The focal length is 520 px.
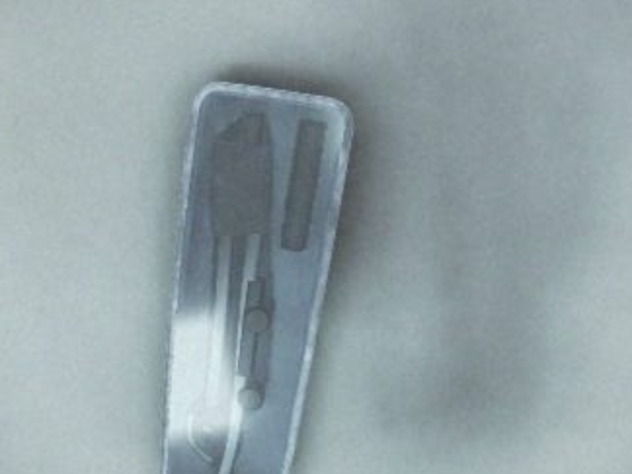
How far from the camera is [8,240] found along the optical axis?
140 mm

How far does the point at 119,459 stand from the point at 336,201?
11.4 cm

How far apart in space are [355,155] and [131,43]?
2.72 inches

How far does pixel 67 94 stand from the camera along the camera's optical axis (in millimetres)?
132

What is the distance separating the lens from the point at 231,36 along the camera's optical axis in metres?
0.13

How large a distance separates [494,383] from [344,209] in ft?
0.24

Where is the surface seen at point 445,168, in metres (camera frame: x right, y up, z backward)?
(0.036, 0.019, -0.141)

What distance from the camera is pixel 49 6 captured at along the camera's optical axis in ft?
0.41

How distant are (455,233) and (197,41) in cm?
8.9

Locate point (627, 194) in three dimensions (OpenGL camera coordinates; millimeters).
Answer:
(98, 15, -144)

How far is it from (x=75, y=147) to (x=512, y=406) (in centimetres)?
15.8

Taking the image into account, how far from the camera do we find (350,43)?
0.435 ft

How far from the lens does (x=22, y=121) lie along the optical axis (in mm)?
133

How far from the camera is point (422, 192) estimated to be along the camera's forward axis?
142 millimetres

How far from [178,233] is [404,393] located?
0.08m

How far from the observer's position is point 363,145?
139 mm

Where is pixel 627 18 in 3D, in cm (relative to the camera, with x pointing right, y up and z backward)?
(9.7, 6.9, -13.2)

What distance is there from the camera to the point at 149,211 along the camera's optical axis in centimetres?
14.0
